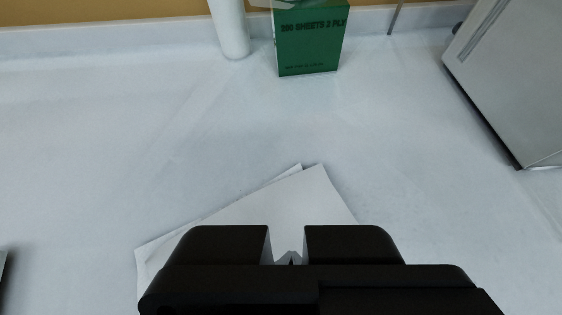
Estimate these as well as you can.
Seen from the camera, the green tissue box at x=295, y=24 lies at a depth of 31.8 cm.
Along where the gripper points, the separation between its tips and point x=211, y=158 is 16.7 cm.
Point x=155, y=149 lies to the gripper's left.
